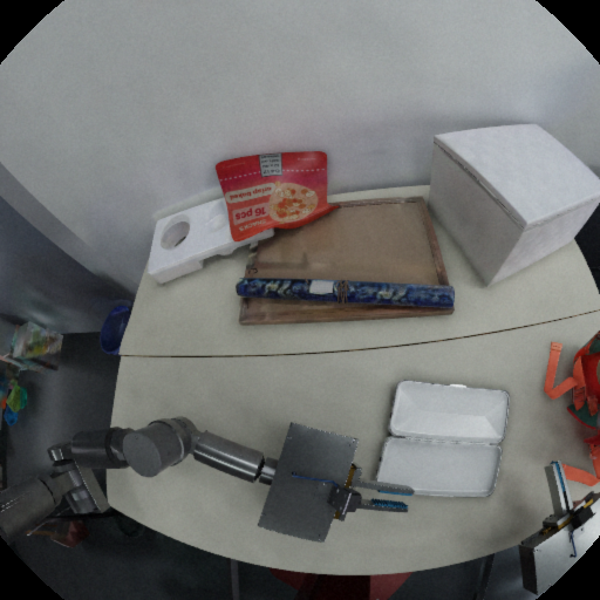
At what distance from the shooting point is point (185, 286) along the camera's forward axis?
59.5cm

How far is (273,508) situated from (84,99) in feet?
2.694

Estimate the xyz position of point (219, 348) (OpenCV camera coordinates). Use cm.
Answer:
(-15.8, 9.6, 49.5)

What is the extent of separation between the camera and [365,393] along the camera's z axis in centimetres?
39.5

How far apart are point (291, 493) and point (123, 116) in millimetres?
749

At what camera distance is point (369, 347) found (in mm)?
426

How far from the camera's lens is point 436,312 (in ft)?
1.329

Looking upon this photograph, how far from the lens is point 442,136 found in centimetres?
36.0

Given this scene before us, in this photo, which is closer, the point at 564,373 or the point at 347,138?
the point at 564,373

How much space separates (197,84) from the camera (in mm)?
363

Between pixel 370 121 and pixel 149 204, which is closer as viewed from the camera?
pixel 370 121

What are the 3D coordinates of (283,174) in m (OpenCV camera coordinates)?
(-0.037, -0.271, 0.520)

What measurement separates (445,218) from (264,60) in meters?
0.472

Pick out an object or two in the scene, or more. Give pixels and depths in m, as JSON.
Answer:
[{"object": "red food pouch", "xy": [277, 195], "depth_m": 0.521}, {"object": "blue patterned roll", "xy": [408, 293], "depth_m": 0.392}, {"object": "large white lidded box", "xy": [490, 215], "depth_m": 0.324}]

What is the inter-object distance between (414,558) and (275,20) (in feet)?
2.966

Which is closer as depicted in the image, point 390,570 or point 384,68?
point 390,570

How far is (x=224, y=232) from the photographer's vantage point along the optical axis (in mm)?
566

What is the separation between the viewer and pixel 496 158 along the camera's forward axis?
31.0 cm
